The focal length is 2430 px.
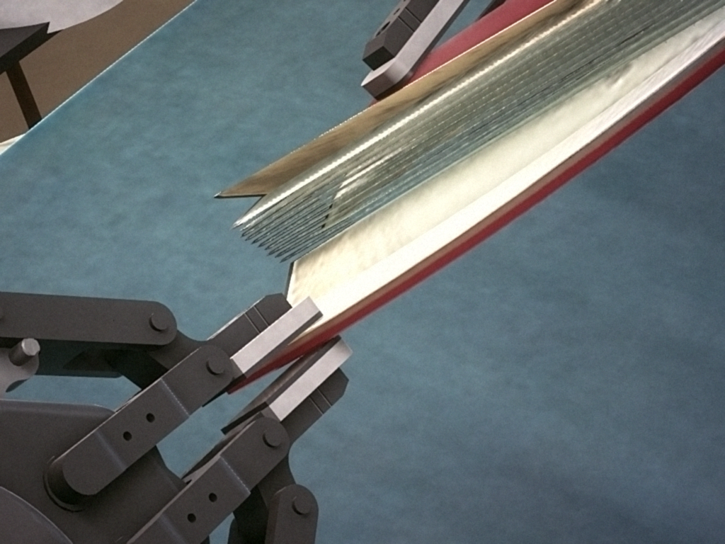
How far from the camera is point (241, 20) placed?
43.93 inches

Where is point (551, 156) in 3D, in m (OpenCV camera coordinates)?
(0.047, -0.029, 0.611)

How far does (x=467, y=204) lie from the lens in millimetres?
639

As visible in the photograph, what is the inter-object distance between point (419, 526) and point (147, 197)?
0.718ft

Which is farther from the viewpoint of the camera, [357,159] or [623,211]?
[623,211]

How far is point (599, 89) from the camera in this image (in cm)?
60.8

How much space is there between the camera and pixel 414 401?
3.052 ft

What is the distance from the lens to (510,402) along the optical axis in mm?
928

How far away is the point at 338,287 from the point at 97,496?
11.3 centimetres

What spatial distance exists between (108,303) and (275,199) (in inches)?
3.47

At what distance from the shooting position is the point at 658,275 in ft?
3.21

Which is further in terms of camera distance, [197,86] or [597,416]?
[197,86]

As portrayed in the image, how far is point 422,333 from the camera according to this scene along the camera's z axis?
0.96 meters

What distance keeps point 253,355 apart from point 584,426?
0.31m

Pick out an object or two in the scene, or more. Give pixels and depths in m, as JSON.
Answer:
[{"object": "folding hand fan", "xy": [417, 114], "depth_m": 0.641}]

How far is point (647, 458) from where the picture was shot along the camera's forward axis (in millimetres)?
904

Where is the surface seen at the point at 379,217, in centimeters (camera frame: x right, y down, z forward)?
(0.5, -1.5, 67.3)

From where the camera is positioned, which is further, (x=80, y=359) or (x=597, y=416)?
(x=597, y=416)
